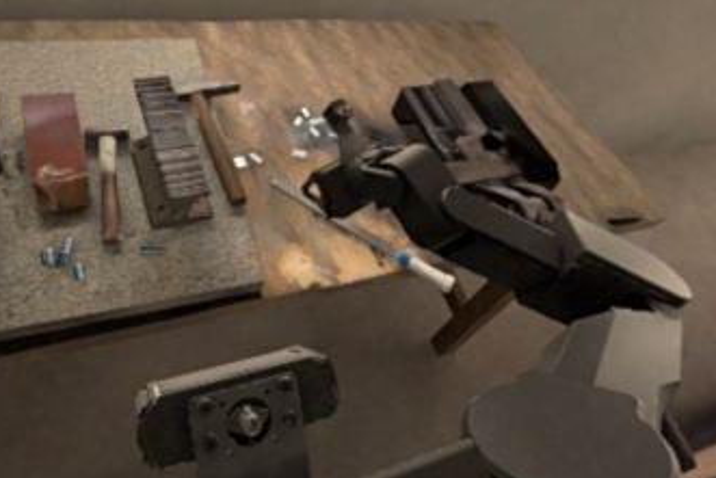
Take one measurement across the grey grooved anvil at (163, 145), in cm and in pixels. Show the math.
Physical size: about 24.6 cm
Edges: (145, 77), (184, 224)
Apparent size = sqrt((184 - 145)^2 + (224 - 77)^2) = 152 px
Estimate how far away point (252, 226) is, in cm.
86.0
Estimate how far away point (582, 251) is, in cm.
52.9
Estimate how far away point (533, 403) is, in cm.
34.7
